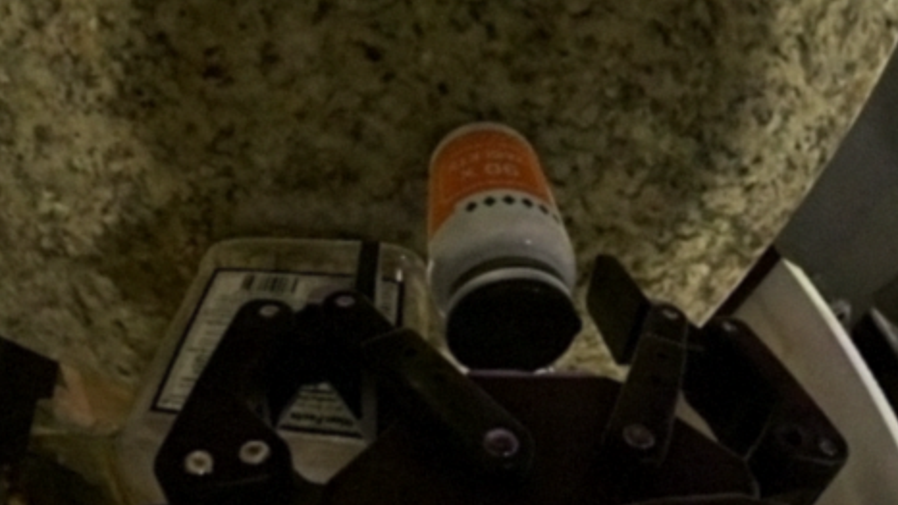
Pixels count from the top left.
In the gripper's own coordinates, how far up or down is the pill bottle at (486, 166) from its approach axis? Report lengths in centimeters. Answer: Move the gripper 3.2cm up.
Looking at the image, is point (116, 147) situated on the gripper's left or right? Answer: Left for point (116, 147).
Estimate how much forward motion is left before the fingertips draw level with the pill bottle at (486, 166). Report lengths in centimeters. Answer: 1.3cm from the fingertips.
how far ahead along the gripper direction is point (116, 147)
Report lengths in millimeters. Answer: Point (116, 147) is 65mm ahead.
